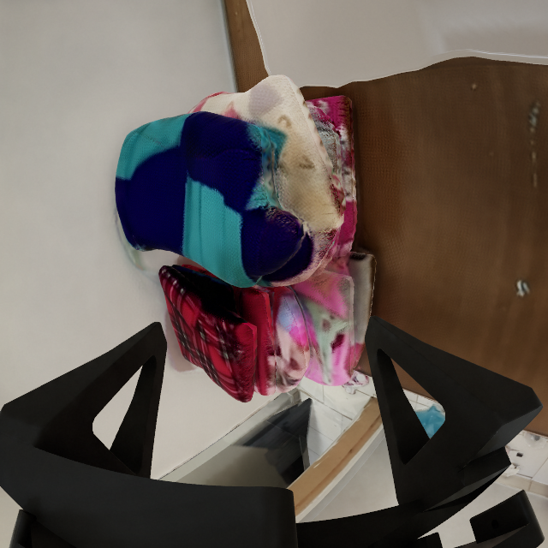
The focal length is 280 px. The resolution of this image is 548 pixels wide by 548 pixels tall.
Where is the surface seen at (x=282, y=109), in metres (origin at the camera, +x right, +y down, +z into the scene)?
(0.006, -0.116, 0.175)

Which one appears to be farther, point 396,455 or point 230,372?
point 230,372

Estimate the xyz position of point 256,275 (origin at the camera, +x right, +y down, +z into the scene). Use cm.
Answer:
(-1.3, 0.1, 20.7)

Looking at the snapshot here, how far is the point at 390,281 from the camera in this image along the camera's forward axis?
0.301m

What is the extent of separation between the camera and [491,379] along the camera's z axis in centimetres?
5.4

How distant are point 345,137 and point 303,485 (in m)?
1.260

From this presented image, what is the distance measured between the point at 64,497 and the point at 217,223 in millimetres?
186

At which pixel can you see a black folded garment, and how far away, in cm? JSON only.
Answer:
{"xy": [219, 294], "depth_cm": 25.3}

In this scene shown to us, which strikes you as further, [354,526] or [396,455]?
[396,455]

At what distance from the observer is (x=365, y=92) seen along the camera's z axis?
0.769 ft

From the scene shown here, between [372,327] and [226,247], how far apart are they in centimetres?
12.4

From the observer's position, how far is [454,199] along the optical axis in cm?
21.6

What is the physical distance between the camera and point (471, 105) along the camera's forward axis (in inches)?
6.62

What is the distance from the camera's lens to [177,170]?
21.2 cm

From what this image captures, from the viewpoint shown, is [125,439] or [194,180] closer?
[125,439]

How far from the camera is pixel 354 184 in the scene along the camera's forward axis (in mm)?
272

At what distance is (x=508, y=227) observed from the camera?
0.607ft

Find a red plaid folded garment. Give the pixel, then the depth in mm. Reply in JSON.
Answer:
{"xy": [204, 336], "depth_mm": 271}

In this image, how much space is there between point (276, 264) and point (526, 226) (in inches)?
8.66
